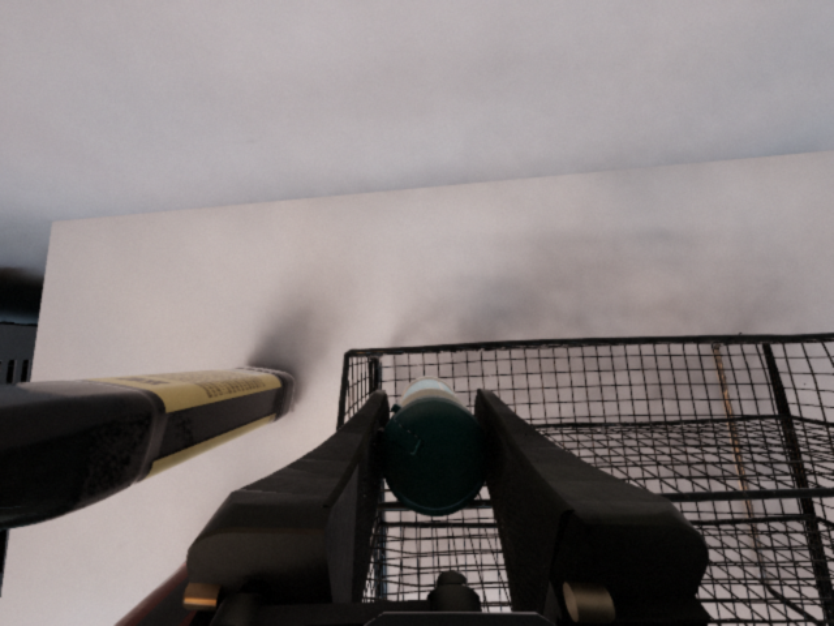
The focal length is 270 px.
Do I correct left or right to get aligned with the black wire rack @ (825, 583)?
right
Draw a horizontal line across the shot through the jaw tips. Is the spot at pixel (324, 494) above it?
no
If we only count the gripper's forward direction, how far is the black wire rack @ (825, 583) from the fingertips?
0.049m
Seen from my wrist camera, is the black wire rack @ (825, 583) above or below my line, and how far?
down 0.186m
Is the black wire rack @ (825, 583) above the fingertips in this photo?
no
